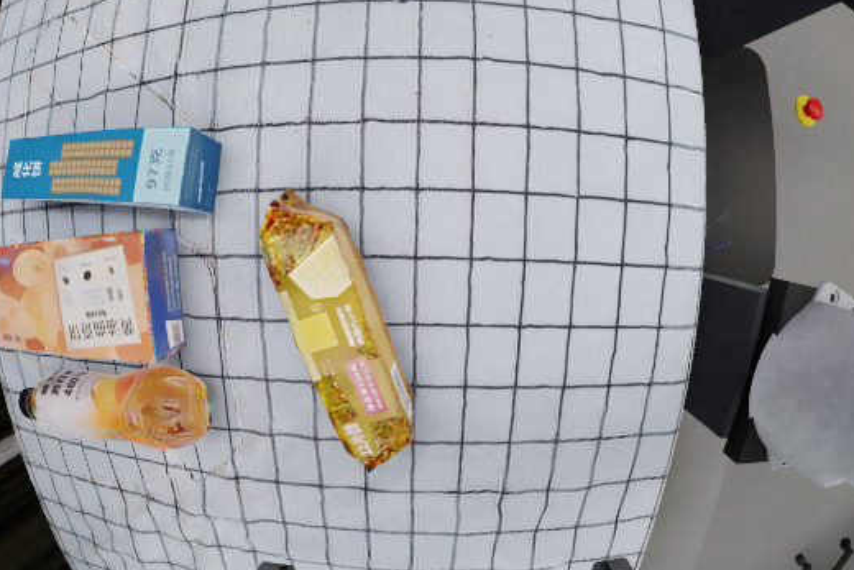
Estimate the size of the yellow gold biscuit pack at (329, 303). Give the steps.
Physical size ≈ 19.0 cm
Edge pixels: (287, 190), (388, 459)
Apparent size = √((388 - 287)² + (459 - 190)²) = 287 px
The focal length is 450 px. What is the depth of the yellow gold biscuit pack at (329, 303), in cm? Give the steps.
Distance = focal length · physical size / apparent size = 450 · 19.0 / 287 = 29.8 cm
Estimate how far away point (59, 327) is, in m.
0.263
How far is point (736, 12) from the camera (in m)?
0.407
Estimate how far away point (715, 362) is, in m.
0.374
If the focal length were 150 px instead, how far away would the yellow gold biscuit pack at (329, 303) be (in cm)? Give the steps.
Distance = focal length · physical size / apparent size = 150 · 19.0 / 287 = 9.9 cm
